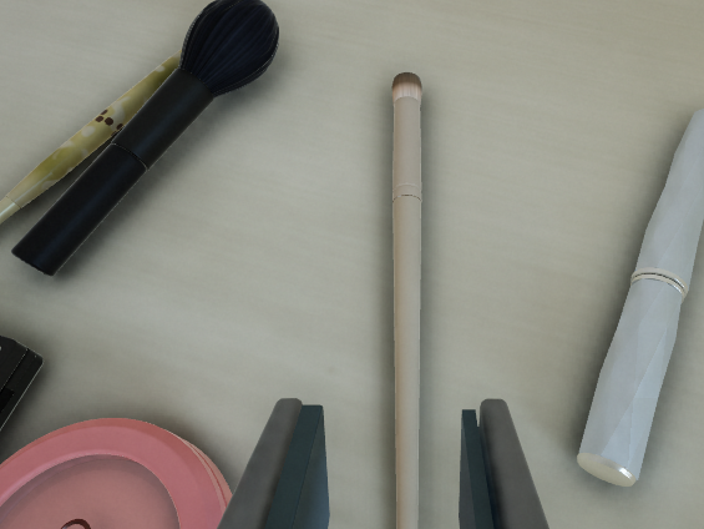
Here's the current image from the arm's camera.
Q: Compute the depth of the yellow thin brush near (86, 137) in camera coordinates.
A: 180 millimeters
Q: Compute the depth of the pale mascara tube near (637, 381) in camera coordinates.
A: 130 millimeters
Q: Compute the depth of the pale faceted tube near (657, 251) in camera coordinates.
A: 150 millimeters
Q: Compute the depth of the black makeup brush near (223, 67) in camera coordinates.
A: 179 millimeters
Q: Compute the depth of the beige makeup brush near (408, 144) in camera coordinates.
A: 175 millimeters
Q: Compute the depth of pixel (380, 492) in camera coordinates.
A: 132 millimeters
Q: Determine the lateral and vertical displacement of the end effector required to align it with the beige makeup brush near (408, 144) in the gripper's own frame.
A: 1 millimeter to the right and 29 millimeters up
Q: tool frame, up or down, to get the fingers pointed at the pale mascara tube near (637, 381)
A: down
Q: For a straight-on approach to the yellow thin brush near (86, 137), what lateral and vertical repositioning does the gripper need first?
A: 101 millimeters to the left and 30 millimeters up
